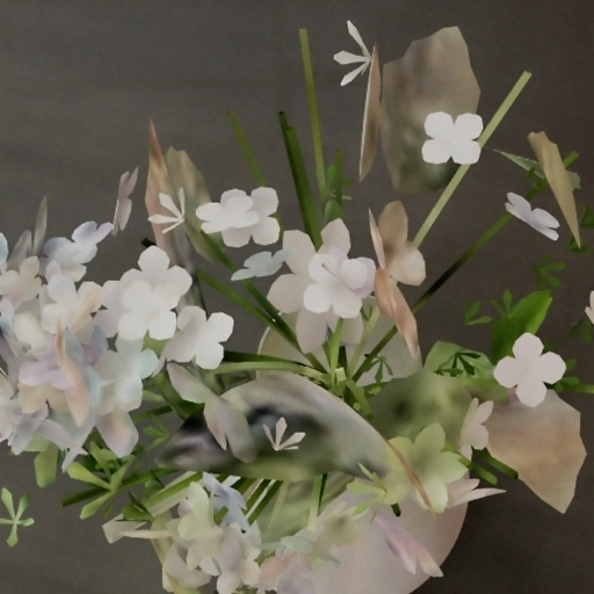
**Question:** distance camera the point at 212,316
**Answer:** 0.555 metres.

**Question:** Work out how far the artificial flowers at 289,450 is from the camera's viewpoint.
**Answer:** 0.595 metres.

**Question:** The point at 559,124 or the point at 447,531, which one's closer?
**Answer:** The point at 447,531.

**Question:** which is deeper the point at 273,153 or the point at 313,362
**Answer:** The point at 273,153.

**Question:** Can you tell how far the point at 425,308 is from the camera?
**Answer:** 0.873 metres.

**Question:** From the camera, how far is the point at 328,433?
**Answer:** 0.583 metres.

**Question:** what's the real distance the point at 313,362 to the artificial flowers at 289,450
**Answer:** 0.066 metres.

